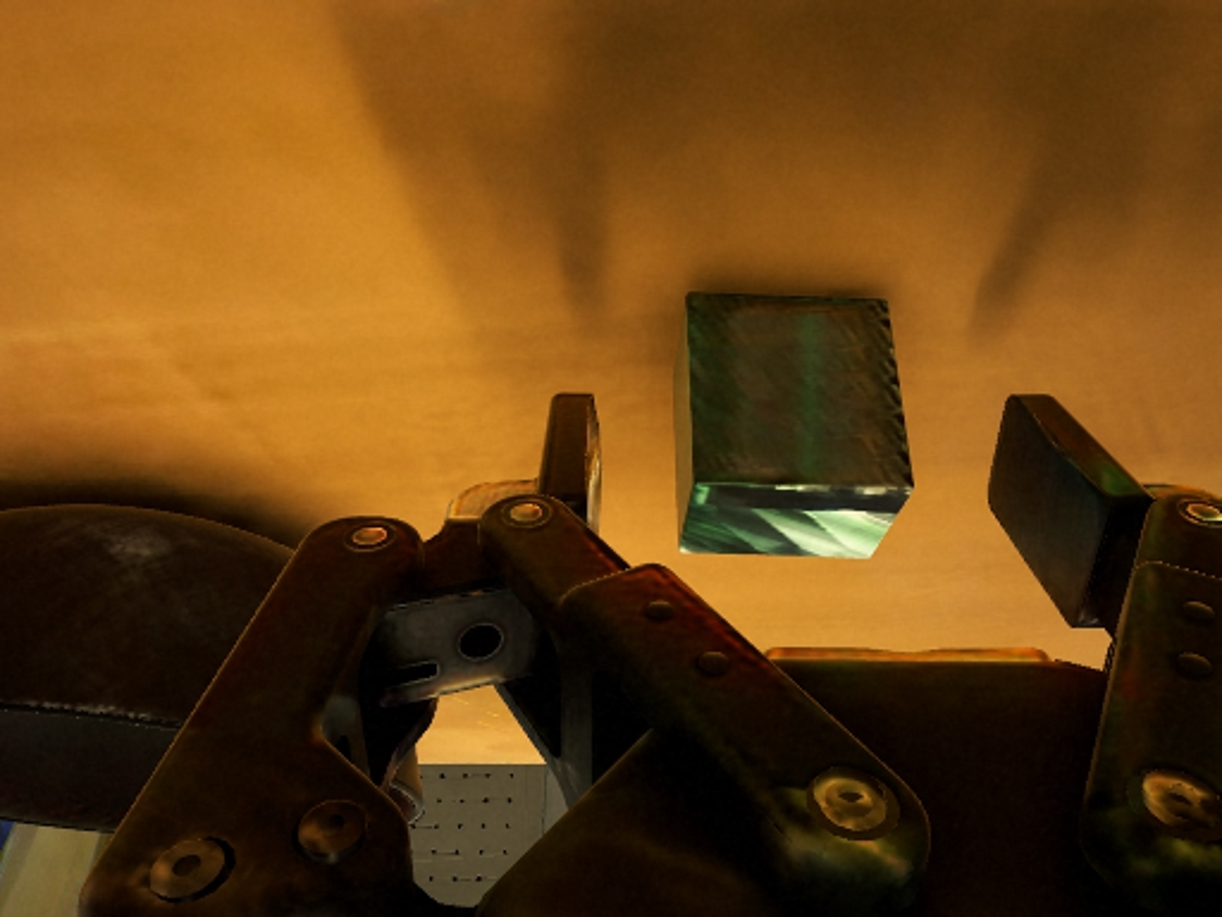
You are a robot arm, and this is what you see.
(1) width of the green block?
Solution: The breadth of the green block is about 44 mm.
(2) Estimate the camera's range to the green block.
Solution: The image puts the green block at a depth of 171 mm.
